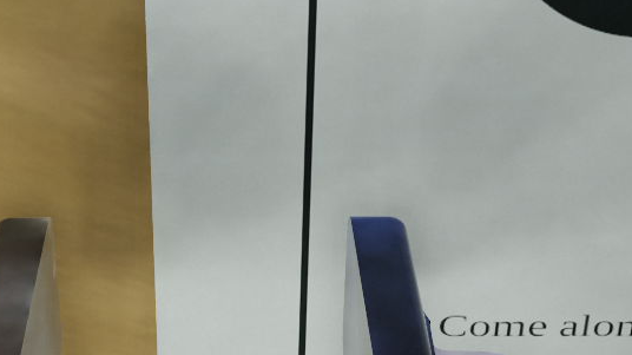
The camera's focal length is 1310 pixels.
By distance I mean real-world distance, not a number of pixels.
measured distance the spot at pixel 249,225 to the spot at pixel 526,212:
0.039 m
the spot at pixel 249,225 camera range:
0.183 m
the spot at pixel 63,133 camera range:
0.176 m
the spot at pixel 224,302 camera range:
0.189 m
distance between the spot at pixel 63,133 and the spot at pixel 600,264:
0.078 m
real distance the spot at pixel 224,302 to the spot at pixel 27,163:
0.035 m
